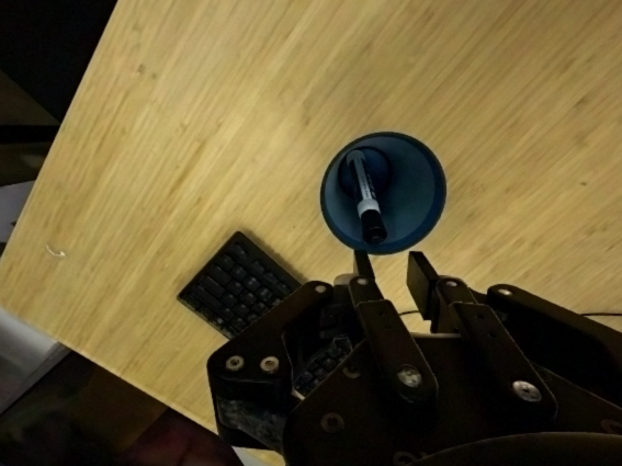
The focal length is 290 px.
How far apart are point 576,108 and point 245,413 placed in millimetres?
381

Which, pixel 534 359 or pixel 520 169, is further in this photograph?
pixel 520 169

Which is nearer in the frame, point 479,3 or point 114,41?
point 479,3

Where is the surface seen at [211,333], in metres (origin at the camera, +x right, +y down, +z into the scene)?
(-0.135, 0.137, 0.398)

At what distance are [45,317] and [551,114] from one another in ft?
2.161

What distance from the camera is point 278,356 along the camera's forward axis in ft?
0.271

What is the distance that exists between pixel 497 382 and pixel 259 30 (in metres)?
0.322

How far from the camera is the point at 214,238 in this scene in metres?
0.351

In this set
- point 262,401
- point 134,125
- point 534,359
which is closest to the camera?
point 262,401

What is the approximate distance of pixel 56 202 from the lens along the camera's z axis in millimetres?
350

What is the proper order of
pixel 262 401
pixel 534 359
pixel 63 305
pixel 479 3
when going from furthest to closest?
pixel 63 305 → pixel 479 3 → pixel 534 359 → pixel 262 401

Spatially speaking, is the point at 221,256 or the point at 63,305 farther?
the point at 63,305

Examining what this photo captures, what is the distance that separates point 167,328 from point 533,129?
0.493 meters

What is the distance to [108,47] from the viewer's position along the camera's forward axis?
0.953ft

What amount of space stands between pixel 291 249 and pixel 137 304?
8.80 inches

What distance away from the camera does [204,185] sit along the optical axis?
0.330 metres

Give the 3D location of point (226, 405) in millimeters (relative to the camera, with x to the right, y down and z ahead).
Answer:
(-23, 46, 78)

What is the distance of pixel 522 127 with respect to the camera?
0.939ft

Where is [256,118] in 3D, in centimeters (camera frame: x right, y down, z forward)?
(-5.7, -11.8, 30.2)

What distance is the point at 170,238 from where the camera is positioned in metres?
0.355

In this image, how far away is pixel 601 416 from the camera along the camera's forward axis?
64mm

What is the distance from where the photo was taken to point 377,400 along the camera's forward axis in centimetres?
7.0

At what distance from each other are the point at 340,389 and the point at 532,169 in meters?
0.335
